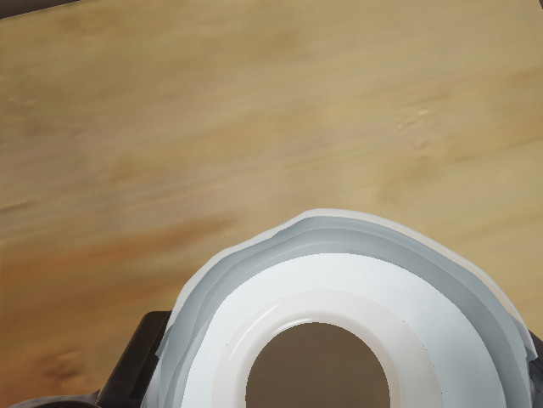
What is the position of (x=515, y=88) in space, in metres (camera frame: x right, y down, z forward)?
(0.079, -0.037, 0.191)

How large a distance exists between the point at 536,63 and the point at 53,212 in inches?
6.36

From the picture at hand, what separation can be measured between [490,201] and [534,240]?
0.057 feet

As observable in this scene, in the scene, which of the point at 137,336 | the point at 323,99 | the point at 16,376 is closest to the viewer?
the point at 137,336

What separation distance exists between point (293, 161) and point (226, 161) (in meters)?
0.021

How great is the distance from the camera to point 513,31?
0.641ft

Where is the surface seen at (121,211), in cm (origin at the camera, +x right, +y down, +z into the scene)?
(-4.6, 0.2, 18.0)

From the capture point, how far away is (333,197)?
0.182 metres

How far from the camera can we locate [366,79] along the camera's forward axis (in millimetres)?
191

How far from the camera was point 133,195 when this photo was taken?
181 millimetres

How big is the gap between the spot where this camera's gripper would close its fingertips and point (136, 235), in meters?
0.088

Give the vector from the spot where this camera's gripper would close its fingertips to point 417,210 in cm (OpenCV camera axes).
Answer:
(3.5, -2.6, 7.2)

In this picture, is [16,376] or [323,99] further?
[323,99]

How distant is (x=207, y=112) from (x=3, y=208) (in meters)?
0.069

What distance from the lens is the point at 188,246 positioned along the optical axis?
0.178m

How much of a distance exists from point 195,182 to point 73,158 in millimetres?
39

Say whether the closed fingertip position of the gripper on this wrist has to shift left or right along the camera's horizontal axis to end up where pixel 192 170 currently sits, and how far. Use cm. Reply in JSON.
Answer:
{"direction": "left", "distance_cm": 3.4}

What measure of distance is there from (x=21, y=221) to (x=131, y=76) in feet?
0.186

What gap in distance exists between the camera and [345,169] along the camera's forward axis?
7.24 inches

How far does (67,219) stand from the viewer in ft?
0.587

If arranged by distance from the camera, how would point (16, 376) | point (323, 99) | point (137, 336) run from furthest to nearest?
point (323, 99)
point (16, 376)
point (137, 336)

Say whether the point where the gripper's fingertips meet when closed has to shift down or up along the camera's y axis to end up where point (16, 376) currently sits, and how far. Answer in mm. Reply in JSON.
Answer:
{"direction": "down", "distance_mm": 22}

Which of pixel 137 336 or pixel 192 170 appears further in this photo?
pixel 192 170

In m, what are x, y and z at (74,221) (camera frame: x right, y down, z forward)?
(-0.060, 0.005, 0.179)

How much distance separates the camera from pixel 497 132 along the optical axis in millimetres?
187

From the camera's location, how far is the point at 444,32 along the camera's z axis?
0.195 metres

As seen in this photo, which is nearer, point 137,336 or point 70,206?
point 137,336
